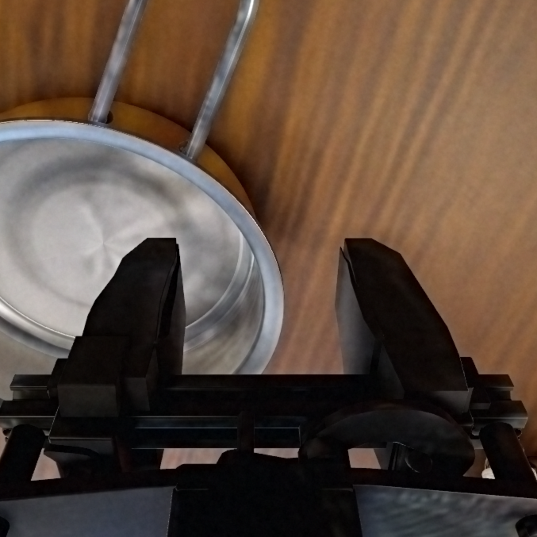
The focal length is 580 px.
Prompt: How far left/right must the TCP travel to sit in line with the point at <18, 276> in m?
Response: left: 0.071 m

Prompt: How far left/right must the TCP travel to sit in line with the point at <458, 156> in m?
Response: right: 0.052 m

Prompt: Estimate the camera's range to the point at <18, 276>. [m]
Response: 0.170 m

